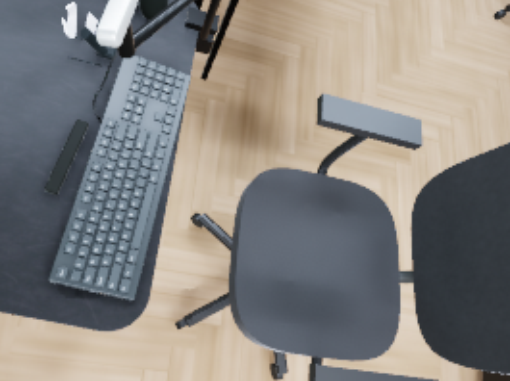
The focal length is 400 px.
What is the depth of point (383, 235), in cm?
108.3
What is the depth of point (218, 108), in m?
1.643
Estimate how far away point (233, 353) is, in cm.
136.7
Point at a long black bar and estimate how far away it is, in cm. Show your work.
Location: (74, 147)
Edges: (50, 193), (83, 121)
Span in pixels = √((83 − 50)² + (193 − 121)²) = 79 px
Real span ≈ 13.9 cm
Depth = focal length × real span ÷ span in pixels = 400 × 13.9 ÷ 79 = 70.4 cm
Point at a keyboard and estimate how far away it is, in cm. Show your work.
Location: (127, 208)
Edges: (86, 167), (163, 186)
Span in pixels = √((163 − 86)² + (186 − 167)²) = 79 px
Real span ≈ 13.0 cm
Depth = focal length × real span ÷ span in pixels = 400 × 13.0 ÷ 79 = 65.8 cm
